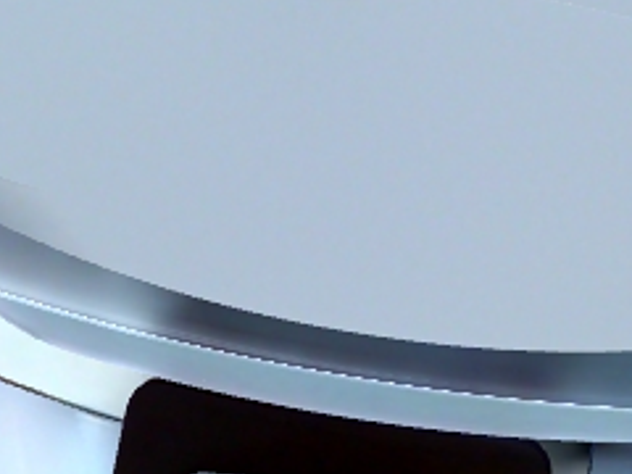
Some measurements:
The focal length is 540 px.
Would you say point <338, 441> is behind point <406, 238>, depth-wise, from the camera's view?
Yes.

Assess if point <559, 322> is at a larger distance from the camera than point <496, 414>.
Yes.

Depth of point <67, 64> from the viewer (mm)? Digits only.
131

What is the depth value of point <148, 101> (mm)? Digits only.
132

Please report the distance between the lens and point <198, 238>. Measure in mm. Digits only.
123

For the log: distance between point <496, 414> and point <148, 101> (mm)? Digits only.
108

